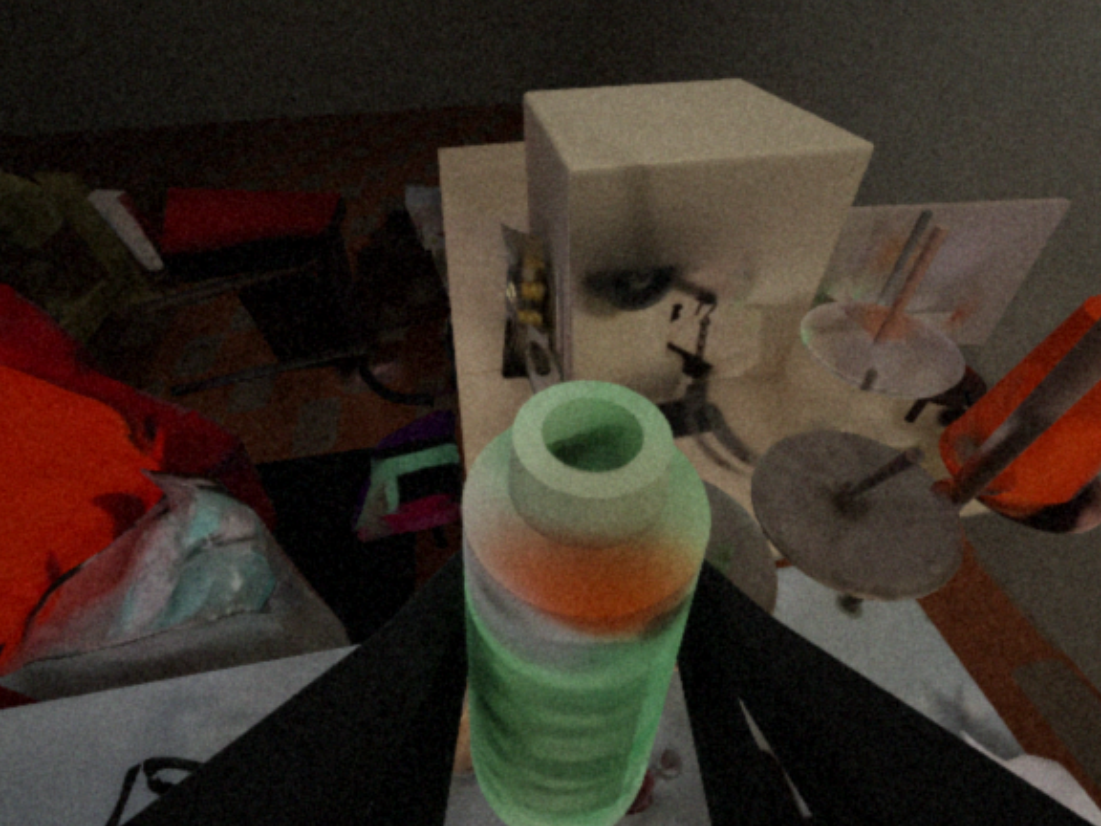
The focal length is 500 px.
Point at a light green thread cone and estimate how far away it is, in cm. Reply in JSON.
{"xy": [616, 553], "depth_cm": 6.7}
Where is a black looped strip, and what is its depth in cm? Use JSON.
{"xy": [155, 765], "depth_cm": 31.6}
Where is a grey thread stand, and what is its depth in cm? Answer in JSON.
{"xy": [870, 545], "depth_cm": 27.0}
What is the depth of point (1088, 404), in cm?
28.1
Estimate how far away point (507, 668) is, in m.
0.080
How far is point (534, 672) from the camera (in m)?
0.076
